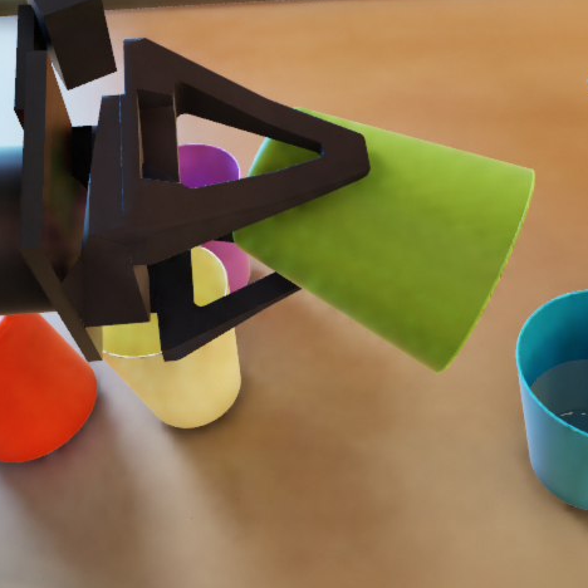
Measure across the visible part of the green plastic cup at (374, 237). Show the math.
Real span: about 6.4 cm
Edge pixels: (339, 311), (423, 139)
Apparent span = sqrt((423 - 339)^2 + (311 - 139)^2) = 191 px
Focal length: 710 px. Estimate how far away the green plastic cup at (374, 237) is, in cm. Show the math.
Depth = focal length * real span / apparent span = 710 * 6.4 / 191 = 23.8 cm
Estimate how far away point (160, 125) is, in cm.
21.0
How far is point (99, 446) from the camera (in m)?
0.407
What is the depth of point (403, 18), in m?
0.683
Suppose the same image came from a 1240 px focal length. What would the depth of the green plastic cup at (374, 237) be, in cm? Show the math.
Depth = focal length * real span / apparent span = 1240 * 6.4 / 191 = 41.5 cm
